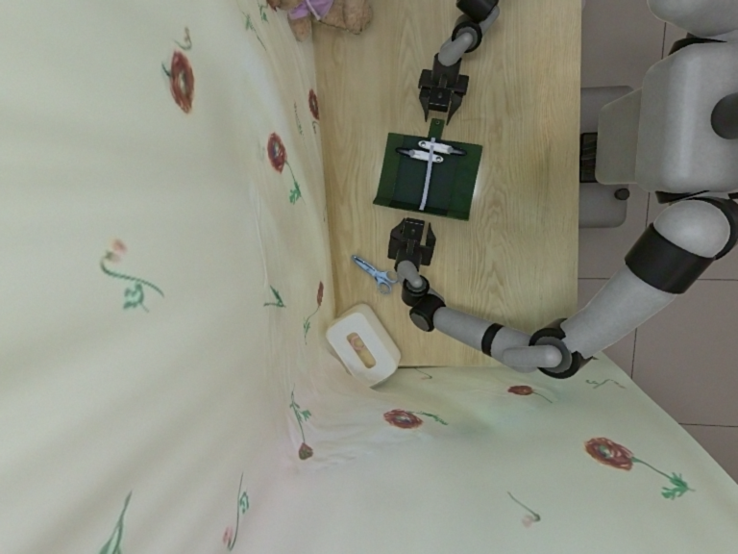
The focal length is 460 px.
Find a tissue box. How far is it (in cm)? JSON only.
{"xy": [373, 333], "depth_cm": 110.9}
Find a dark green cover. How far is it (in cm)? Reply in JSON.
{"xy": [405, 179], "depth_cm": 110.7}
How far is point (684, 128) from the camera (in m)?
0.62
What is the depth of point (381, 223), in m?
1.14
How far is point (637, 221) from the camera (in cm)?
173.9
